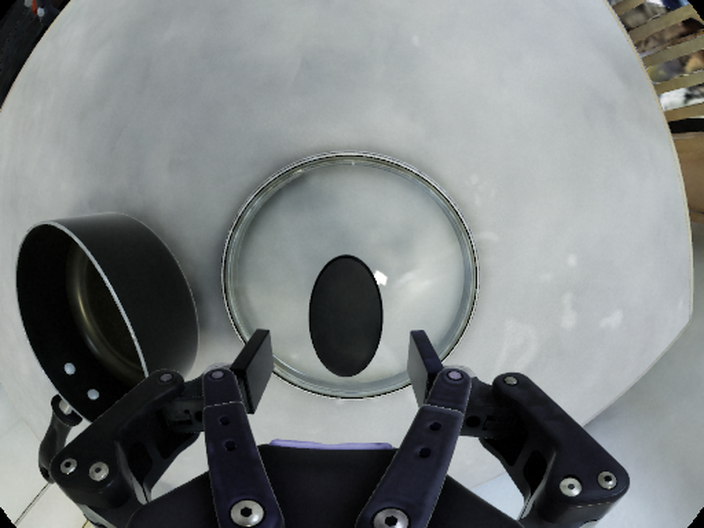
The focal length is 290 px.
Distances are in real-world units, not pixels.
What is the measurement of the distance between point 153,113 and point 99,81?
0.091 m

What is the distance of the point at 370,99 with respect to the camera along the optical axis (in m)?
0.167

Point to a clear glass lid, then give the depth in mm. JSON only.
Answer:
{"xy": [296, 278], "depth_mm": 167}

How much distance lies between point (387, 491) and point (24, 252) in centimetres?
26.8

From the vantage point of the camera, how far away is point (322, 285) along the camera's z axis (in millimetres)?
133

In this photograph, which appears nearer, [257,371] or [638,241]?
[257,371]

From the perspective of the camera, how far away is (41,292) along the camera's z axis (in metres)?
0.153

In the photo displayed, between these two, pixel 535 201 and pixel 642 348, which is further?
pixel 642 348

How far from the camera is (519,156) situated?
0.171 m

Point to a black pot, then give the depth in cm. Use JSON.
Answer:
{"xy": [80, 326], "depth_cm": 19.7}

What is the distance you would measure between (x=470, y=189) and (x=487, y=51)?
10.5 cm

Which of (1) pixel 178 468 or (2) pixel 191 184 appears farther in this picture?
(1) pixel 178 468

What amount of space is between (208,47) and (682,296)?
0.545 metres

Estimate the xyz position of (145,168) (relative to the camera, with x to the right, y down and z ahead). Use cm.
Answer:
(-15.8, -7.3, 17.8)

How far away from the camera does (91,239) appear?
0.120 metres

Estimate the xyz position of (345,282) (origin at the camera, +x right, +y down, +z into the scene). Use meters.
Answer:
(-0.003, 0.008, 0.131)

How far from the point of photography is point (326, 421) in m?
0.224

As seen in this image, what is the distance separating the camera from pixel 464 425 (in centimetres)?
8.3

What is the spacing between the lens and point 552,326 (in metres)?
0.200
